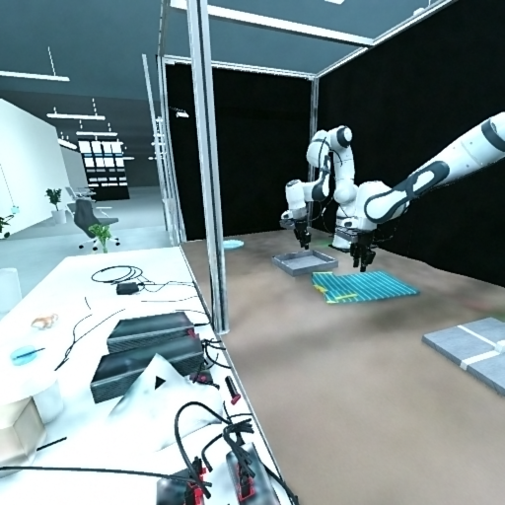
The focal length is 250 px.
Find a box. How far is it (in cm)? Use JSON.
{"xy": [309, 257], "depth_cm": 147.3}
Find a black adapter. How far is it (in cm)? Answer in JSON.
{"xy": [132, 286], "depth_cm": 111.9}
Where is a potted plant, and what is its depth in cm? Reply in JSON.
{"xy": [99, 235], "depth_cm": 217.9}
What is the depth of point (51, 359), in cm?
72.3
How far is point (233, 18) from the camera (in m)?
1.144
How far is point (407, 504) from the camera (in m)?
0.385
